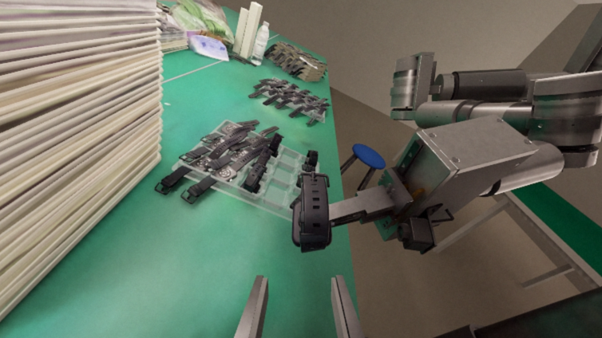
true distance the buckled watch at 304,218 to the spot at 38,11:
242 mm.
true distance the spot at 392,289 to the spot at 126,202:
1516 mm.
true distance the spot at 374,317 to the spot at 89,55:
1471 mm.
